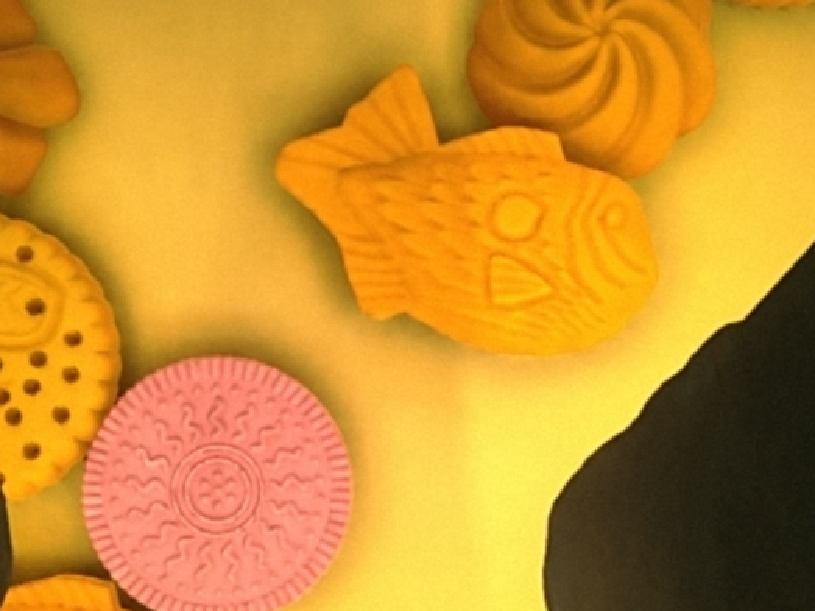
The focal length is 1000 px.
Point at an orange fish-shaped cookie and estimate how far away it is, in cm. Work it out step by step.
Position in the image: (490, 264)
Endpoints: (289, 143), (640, 309)
Size in pixels = sqrt((640 - 289)^2 + (309 - 143)^2) = 388 px
Real size ≈ 6.3 cm
Distance from the camera = focal length * real size / size in pixels = 1000 * 6.3 / 388 = 16.2 cm
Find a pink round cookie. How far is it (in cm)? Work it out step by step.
Position in the image: (229, 507)
Endpoints: (85, 524), (349, 458)
Size in pixels = sqrt((349 - 85)^2 + (524 - 458)^2) = 272 px
Real size ≈ 4.4 cm
Distance from the camera = focal length * real size / size in pixels = 1000 * 4.4 / 272 = 16.2 cm
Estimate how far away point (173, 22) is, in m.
0.18
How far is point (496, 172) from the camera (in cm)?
16.2
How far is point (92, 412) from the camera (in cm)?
16.3
